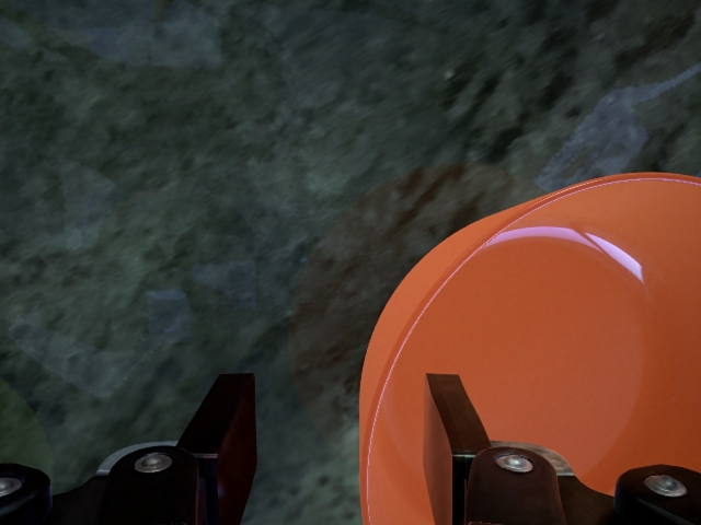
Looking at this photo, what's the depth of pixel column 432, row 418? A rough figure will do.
12 centimetres
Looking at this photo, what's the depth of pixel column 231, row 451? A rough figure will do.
11 centimetres
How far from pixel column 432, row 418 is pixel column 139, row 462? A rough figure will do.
5 centimetres
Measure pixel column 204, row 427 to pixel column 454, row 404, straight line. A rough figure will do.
4 centimetres
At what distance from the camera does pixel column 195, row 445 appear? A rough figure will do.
10 centimetres
